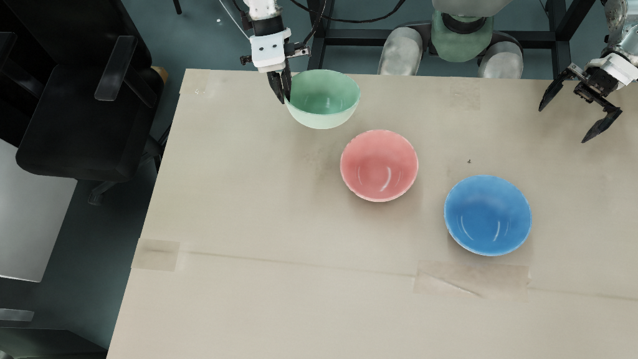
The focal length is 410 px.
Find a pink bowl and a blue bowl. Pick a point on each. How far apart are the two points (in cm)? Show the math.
Pink bowl: at (380, 162), depth: about 75.9 cm
Blue bowl: at (491, 209), depth: about 70.1 cm
Offset across the image: about 19.9 cm
Depth offset = 75.9 - 70.1 = 5.8 cm
Distance = sqrt(offset across the image^2 + depth offset^2) = sqrt(19.9^2 + 5.8^2) = 20.7 cm
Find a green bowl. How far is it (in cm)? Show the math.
Location: (315, 101)
Edges: (284, 99), (359, 99)
Span in the image = 359 - 284 = 75 px
Physical span: about 12.8 cm
Distance from the camera = focal length * physical span / span in the image = 410 * 12.8 / 75 = 70.0 cm
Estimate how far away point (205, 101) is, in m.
0.87
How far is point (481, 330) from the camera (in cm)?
64.0
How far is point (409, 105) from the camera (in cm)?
80.2
